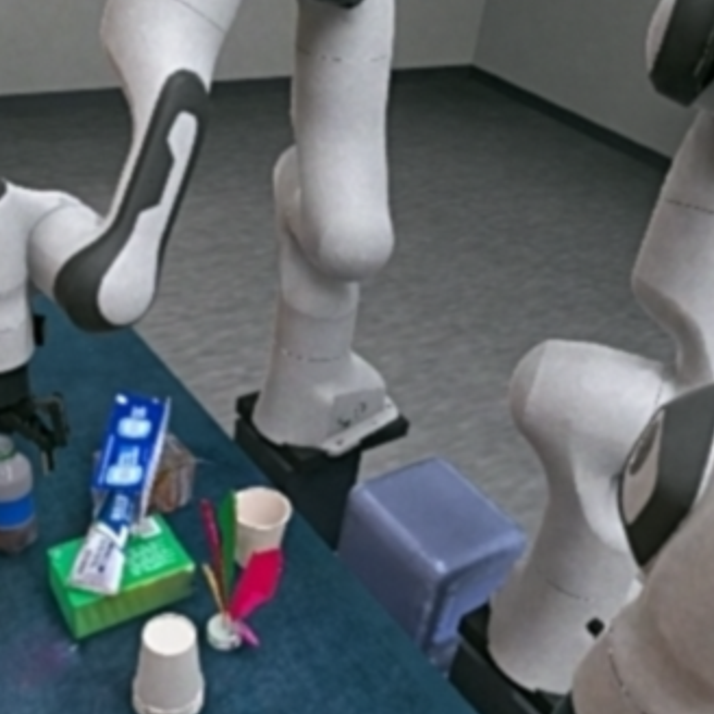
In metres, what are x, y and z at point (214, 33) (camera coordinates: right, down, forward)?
(-0.136, -0.302, 0.901)

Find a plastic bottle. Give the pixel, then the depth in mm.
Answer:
(5, 501), 1019 mm

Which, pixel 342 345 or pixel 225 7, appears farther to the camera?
pixel 342 345

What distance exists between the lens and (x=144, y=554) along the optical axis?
102.5 centimetres

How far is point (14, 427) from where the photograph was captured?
0.980m

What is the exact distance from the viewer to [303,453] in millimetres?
1281

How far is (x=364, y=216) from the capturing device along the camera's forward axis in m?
1.077

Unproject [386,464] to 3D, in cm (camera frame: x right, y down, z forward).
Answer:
(8.0, 30.3, 253.0)

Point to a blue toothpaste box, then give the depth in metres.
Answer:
(138, 429), 1.135 metres

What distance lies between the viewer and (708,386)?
1.563 feet

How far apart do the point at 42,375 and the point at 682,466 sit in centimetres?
114.7

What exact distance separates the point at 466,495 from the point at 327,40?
610mm

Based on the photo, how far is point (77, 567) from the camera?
974 millimetres

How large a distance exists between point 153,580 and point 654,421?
2.194 ft

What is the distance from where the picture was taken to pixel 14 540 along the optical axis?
3.449 ft

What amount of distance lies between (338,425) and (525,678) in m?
0.466

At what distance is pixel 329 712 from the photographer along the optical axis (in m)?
0.947
